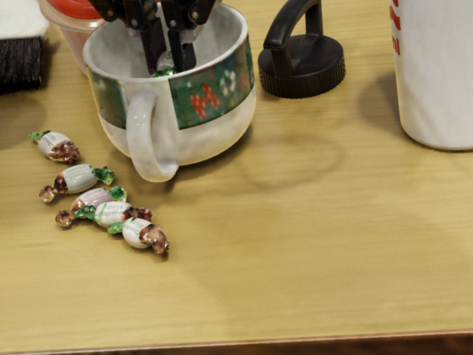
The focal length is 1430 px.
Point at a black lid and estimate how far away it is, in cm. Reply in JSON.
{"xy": [295, 59], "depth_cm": 111.0}
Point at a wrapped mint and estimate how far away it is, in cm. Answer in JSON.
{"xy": [55, 142], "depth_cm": 106.4}
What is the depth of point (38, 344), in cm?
88.6
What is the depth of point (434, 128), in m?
1.005
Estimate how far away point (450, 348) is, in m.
0.852
